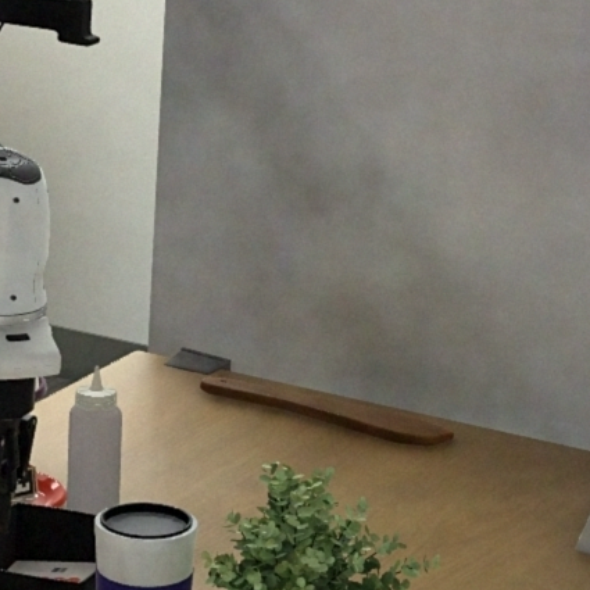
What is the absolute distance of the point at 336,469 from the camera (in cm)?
348.2

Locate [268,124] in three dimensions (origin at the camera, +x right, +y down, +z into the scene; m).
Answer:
(-0.029, -0.189, 3.692)

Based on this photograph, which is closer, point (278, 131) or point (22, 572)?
point (22, 572)

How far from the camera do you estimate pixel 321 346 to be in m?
3.732

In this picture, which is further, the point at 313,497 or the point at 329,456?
the point at 329,456

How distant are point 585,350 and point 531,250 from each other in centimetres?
12.2

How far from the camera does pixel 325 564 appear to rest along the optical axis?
281.3cm

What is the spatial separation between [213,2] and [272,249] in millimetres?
284

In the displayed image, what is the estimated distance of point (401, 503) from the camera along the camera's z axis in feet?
11.155

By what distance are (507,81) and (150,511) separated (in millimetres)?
841

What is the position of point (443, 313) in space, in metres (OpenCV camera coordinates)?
(0.163, 0.020, 3.651)

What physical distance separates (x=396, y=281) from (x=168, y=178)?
0.975 feet

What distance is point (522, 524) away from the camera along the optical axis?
336.4cm

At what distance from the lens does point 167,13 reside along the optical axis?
371.4 cm

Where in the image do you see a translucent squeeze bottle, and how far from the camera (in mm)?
(100, 451), 3158 mm

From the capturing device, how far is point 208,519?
3324mm

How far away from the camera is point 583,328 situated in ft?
11.737

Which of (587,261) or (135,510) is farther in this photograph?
(587,261)
